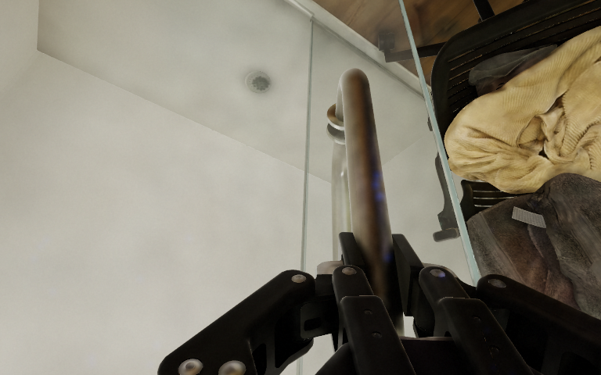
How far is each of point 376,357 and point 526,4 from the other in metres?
0.801

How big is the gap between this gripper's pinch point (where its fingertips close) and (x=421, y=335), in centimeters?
5.2

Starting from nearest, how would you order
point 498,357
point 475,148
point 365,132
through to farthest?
point 498,357 → point 365,132 → point 475,148

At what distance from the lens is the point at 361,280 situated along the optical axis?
0.387ft

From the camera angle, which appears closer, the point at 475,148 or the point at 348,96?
the point at 348,96

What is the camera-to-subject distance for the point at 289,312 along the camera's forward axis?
118mm

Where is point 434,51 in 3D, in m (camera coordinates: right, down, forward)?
(0.428, -0.433, 1.096)

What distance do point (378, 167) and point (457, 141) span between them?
29.64 inches

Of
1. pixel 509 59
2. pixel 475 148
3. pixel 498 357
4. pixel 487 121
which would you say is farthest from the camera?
pixel 475 148

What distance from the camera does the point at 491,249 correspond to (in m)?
0.821

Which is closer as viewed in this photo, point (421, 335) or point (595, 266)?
point (421, 335)

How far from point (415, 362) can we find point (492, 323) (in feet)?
0.076

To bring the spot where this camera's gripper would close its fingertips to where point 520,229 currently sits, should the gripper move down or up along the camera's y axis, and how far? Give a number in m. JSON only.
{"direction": "down", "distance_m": 0.071}

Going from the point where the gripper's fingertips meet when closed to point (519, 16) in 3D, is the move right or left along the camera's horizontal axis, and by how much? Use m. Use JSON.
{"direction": "right", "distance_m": 0.385}

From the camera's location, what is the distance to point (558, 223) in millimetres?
757

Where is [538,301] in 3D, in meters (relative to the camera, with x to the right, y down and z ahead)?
(0.074, 0.036, 0.107)

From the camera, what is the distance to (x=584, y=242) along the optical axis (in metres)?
0.722

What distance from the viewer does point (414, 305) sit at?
13.1 centimetres

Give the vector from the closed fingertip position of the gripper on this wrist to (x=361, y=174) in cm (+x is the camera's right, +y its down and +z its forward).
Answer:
(-0.3, -3.8, 0.6)

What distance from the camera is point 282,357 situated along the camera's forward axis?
0.374 ft

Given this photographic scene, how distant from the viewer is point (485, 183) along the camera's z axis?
3.102 feet

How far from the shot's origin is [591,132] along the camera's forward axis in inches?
30.81

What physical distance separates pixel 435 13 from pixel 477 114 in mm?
543

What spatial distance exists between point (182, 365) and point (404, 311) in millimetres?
91

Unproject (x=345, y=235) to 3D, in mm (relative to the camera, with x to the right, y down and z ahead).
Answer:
(21, 23, 161)

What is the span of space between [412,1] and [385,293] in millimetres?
1217

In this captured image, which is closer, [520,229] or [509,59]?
[509,59]
